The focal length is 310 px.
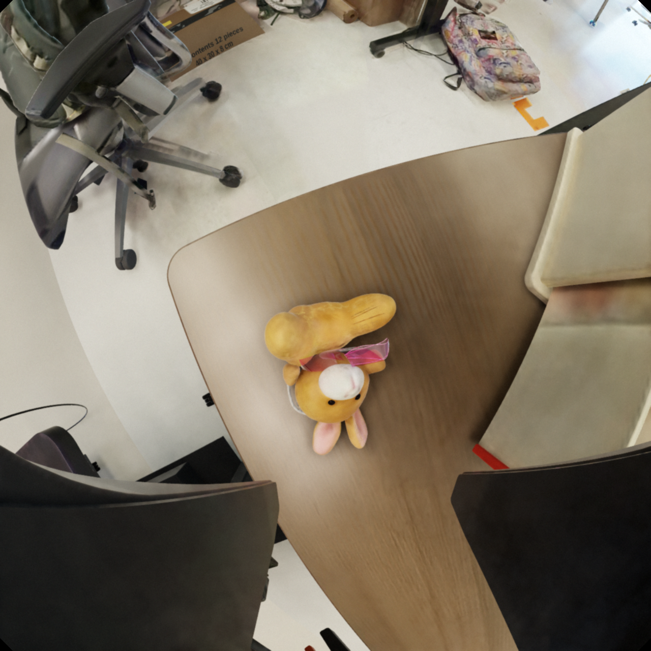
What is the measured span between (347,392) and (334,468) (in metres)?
0.065

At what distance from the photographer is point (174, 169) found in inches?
33.70

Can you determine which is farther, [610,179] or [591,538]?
[610,179]

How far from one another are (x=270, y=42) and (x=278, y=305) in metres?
1.312

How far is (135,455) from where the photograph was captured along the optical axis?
0.872m

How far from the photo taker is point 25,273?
33.51 inches

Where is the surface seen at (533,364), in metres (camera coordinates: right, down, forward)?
(0.112, 0.021, 0.141)

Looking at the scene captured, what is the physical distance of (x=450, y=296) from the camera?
6.31 inches

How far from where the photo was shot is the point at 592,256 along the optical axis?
11.0 centimetres

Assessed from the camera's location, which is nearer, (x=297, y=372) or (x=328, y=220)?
(x=297, y=372)

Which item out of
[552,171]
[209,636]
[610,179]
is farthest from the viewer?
[552,171]

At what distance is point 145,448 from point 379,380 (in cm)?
102.8

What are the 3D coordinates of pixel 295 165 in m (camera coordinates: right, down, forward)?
(-0.092, -0.488, 0.862)

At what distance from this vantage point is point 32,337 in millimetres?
857

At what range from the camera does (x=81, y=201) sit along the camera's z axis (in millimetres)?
851

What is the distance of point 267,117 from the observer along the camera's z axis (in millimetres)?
857

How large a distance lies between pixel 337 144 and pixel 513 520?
40.01 inches
